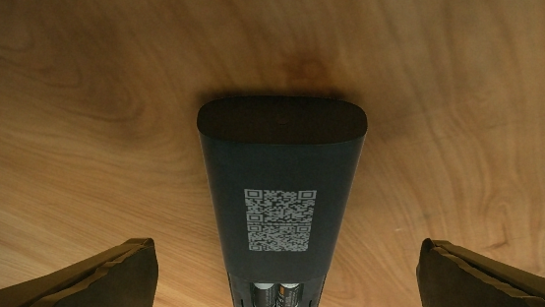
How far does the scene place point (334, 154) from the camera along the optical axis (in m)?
0.120

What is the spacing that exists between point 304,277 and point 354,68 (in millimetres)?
98

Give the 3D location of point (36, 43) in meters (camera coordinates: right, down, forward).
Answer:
(-0.050, -0.023, 0.110)

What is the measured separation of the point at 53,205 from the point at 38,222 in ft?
0.055

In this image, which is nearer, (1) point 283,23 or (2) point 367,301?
(1) point 283,23

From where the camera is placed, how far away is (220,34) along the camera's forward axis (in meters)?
0.108

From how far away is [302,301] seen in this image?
8.56 inches

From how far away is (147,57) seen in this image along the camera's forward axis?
11.3 centimetres

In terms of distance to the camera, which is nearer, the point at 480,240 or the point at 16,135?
the point at 16,135

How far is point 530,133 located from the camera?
0.455 ft

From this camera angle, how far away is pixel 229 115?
12.0 centimetres

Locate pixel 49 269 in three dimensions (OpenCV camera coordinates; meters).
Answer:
(-0.096, 0.050, 0.223)

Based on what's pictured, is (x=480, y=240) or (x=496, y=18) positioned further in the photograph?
(x=480, y=240)

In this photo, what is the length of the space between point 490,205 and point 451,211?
13 millimetres

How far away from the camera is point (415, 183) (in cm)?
16.2

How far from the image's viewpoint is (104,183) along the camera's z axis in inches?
6.33
